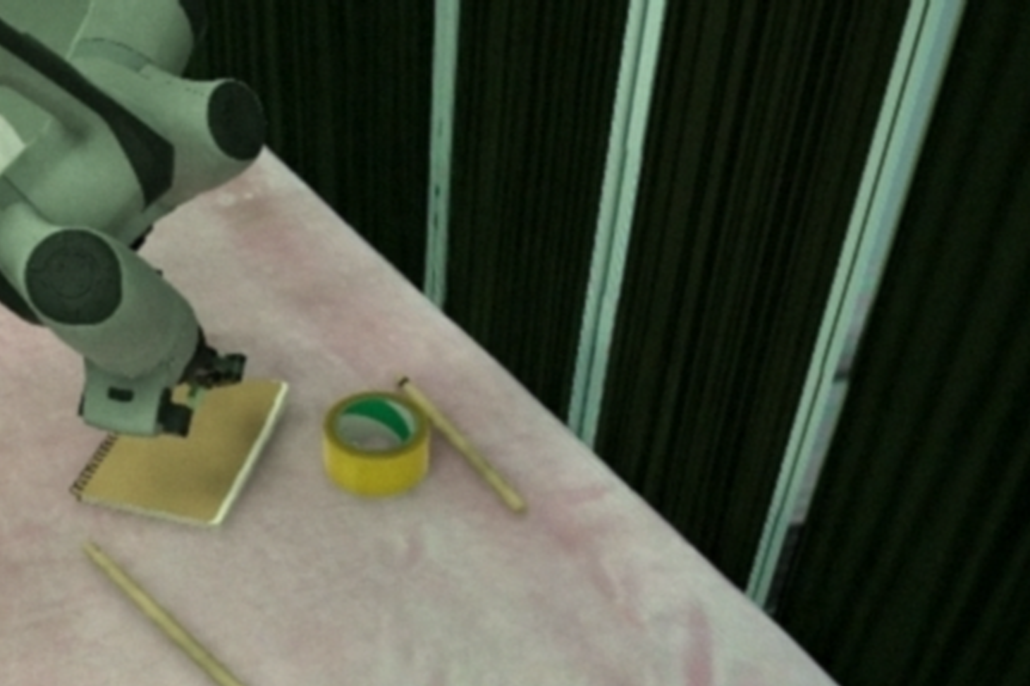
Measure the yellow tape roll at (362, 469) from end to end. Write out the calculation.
Real span ≈ 9.8 cm
Opposite edges: (325, 444), (427, 444)
Span in the image = 427 - 325 = 102 px
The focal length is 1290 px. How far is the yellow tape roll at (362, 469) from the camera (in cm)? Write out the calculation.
Depth = focal length · real span / span in the image = 1290 · 9.8 / 102 = 123.9 cm
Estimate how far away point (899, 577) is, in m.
1.242
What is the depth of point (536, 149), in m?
1.831
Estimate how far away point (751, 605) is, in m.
1.128
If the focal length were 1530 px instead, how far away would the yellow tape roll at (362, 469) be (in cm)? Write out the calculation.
Depth = focal length · real span / span in the image = 1530 · 9.8 / 102 = 147.0 cm
